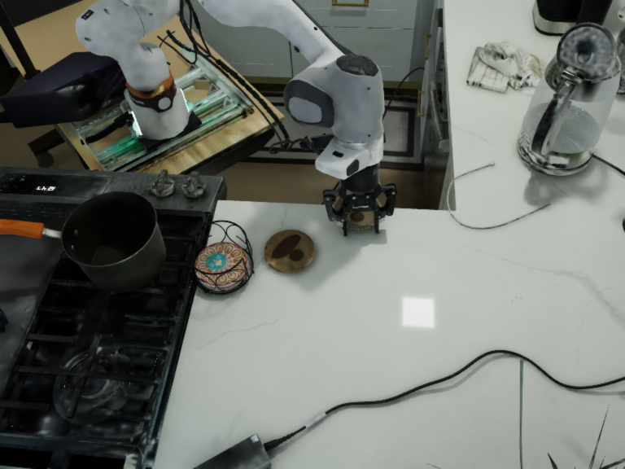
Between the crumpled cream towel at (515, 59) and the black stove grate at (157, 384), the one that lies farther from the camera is the crumpled cream towel.
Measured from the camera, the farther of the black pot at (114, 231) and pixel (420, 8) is pixel (420, 8).
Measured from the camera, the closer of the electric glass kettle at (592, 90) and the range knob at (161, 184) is the electric glass kettle.
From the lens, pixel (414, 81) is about 2.64 meters away.
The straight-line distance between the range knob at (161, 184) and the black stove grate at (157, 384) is 0.44 meters.
